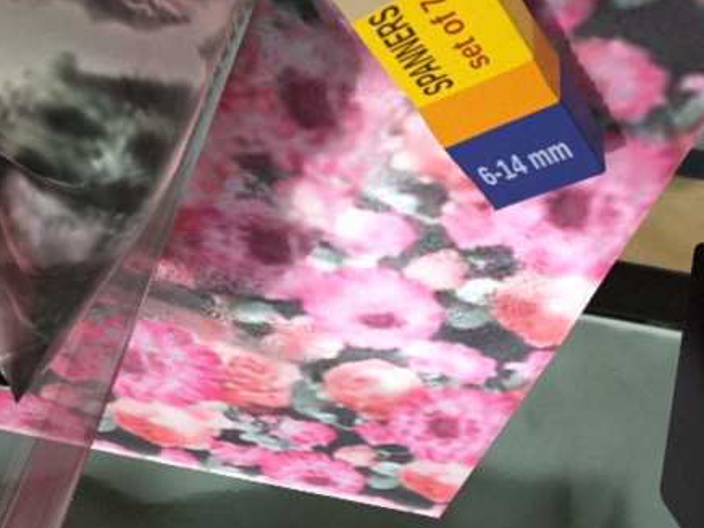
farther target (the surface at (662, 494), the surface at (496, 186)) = surface at (496, 186)
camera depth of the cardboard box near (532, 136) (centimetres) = 24
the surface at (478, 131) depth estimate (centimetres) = 24
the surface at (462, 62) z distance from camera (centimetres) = 22
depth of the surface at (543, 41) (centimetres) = 23
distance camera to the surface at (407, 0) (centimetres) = 21
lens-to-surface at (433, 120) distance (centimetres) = 24
